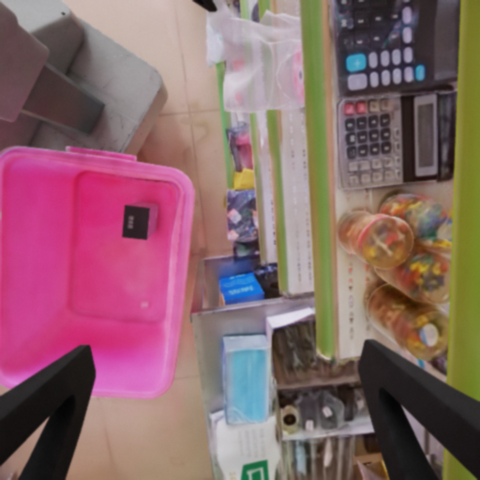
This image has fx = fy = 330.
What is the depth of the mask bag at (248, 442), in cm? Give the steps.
Actual size ≈ 14.2 cm
Endpoints: (215, 447), (276, 439)
Size in pixels = √((276 − 215)² + (447 − 439)²) = 62 px
Distance from the camera = focal length × actual size / size in pixels = 330 × 14.2 / 62 = 75.6 cm
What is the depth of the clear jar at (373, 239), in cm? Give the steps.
Actual size ≈ 9.3 cm
Endpoints: (337, 230), (411, 249)
Size in pixels = √((411 − 337)² + (249 − 230)²) = 76 px
Distance from the camera = focal length × actual size / size in pixels = 330 × 9.3 / 76 = 40.4 cm
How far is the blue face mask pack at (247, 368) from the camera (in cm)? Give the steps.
Actual size ≈ 19.5 cm
Endpoints: (247, 335), (249, 423)
Size in pixels = √((249 − 247)² + (423 − 335)²) = 88 px
Distance from the camera = focal length × actual size / size in pixels = 330 × 19.5 / 88 = 73.1 cm
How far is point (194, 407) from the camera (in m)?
1.626
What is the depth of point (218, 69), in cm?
122.3
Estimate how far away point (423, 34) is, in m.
0.392
